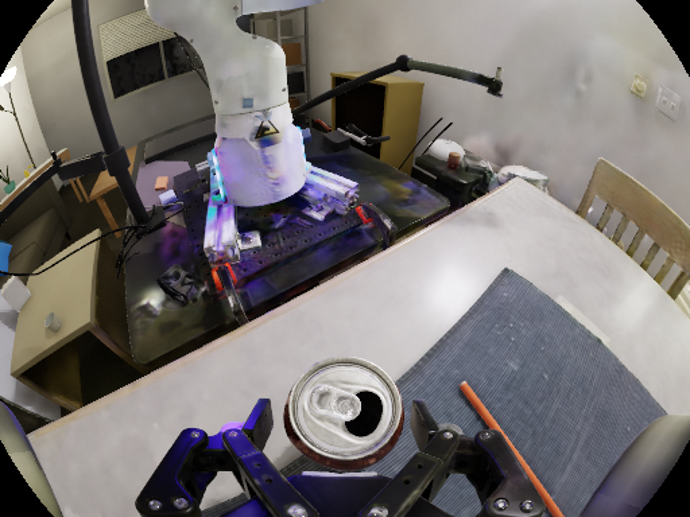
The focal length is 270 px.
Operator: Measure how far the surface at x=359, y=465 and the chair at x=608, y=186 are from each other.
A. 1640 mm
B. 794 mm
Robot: B
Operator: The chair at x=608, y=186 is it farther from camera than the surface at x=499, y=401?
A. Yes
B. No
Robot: A
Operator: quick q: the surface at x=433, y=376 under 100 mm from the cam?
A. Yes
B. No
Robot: B
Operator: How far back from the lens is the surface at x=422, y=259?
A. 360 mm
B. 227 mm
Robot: A
